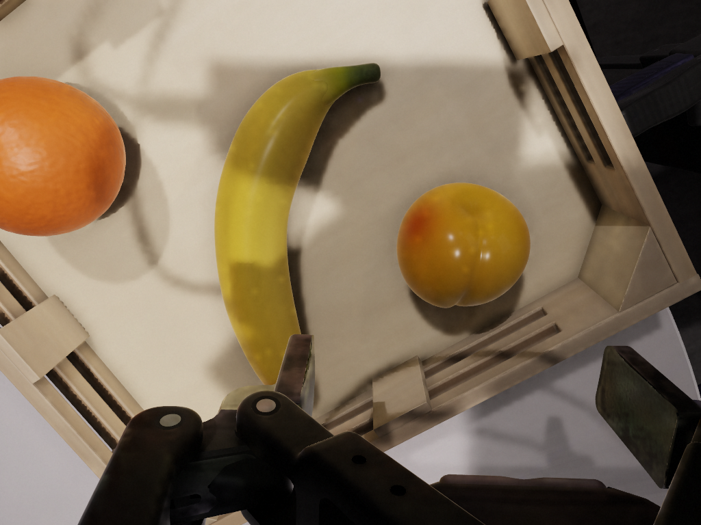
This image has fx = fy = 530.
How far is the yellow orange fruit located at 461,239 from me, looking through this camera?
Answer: 8.7 inches
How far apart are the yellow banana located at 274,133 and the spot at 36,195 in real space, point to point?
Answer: 3.9 inches
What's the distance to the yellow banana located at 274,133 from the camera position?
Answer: 9.1 inches
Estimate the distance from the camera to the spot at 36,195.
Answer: 8.3 inches
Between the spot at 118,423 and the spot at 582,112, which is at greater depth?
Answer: the spot at 118,423
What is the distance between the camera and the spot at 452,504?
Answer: 3.1 inches
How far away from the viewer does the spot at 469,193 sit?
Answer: 9.4 inches
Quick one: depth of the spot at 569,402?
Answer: 12.3 inches
